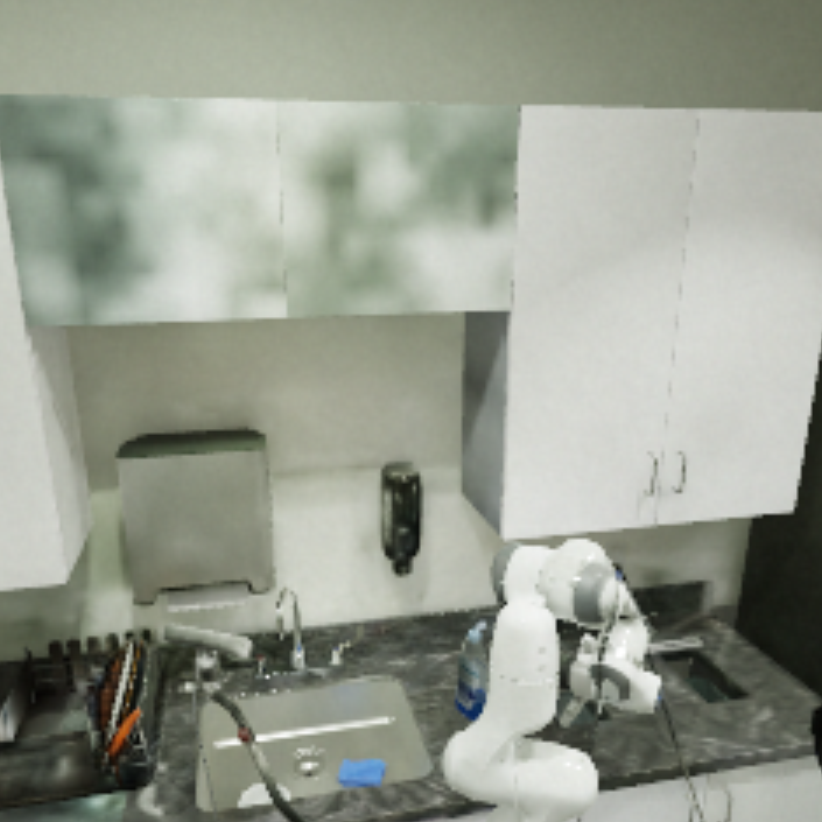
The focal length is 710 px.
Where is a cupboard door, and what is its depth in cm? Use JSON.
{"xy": [571, 288], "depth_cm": 154.5}
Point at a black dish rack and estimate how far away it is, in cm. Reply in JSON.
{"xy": [19, 743], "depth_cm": 152.2}
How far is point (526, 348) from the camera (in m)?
1.563
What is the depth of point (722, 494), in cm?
177.7
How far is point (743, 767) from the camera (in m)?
1.675
